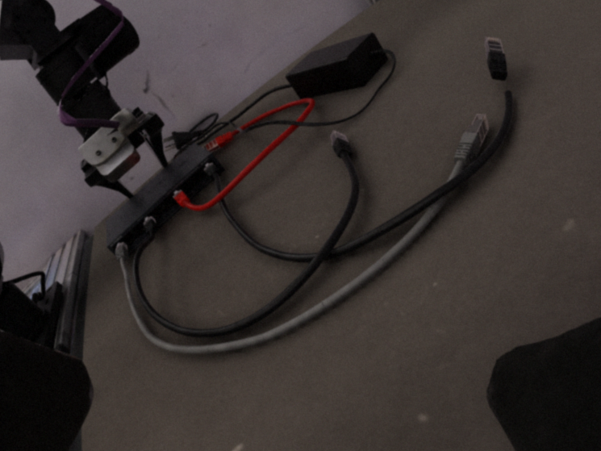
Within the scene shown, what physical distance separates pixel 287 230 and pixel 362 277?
0.098 metres

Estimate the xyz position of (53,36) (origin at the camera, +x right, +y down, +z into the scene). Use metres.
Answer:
(-0.261, -0.196, 0.358)

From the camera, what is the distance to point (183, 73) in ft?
2.228

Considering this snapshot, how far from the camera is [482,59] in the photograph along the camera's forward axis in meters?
0.321

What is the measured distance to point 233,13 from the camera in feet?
2.218

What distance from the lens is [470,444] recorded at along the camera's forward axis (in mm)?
127

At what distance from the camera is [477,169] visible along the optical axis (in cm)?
21.7

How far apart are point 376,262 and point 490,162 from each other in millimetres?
91

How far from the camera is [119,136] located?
1.213 feet

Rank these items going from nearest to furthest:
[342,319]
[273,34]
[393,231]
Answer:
1. [342,319]
2. [393,231]
3. [273,34]

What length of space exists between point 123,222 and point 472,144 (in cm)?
38.6

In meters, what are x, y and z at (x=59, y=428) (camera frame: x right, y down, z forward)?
(-0.047, 0.041, 0.067)

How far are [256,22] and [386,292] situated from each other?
648 millimetres

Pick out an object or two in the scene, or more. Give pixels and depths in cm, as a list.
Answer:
- black ethernet cable (353, 178): 27.5 cm
- red ethernet cable (248, 169): 35.6 cm
- grey ethernet cable (433, 211): 21.8 cm
- black power adapter (353, 57): 40.4 cm

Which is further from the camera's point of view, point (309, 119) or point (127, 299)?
point (309, 119)

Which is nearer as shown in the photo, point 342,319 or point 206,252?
point 342,319

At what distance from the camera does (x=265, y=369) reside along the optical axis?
0.697ft

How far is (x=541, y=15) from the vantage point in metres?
0.316
